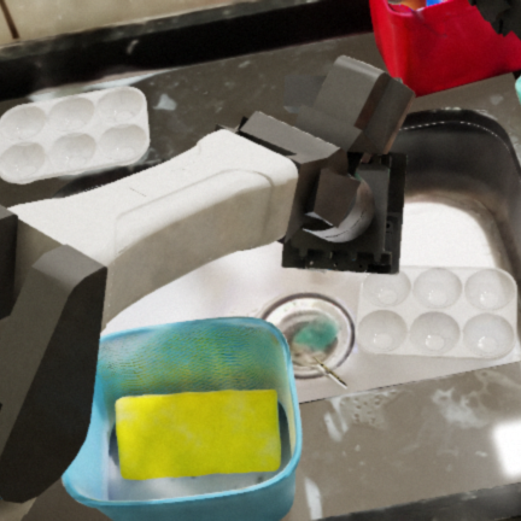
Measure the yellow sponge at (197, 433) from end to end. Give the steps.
Physical size ≈ 12.2 cm
Edge pixels: (117, 439), (279, 428)
Apparent size = √((279 − 117)² + (439 − 428)²) = 162 px
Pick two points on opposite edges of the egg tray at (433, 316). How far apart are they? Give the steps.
Physical size ≈ 15.3 cm
Edge pixels: (357, 308), (517, 315)
Apparent size = √((517 − 357)² + (315 − 308)²) = 160 px
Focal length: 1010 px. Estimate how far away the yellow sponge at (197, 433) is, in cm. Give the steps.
Depth = focal length × physical size / apparent size = 1010 × 12.2 / 162 = 76.1 cm
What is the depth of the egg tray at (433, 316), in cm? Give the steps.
Depth = focal length × physical size / apparent size = 1010 × 15.3 / 160 = 96.6 cm
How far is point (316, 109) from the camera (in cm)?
69.5
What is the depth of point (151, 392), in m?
0.79
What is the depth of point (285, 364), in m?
0.72
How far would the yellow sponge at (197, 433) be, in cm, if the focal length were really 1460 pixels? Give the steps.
Depth = focal length × physical size / apparent size = 1460 × 12.2 / 162 = 110.0 cm
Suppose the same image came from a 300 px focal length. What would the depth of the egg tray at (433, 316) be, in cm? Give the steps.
Depth = focal length × physical size / apparent size = 300 × 15.3 / 160 = 28.7 cm
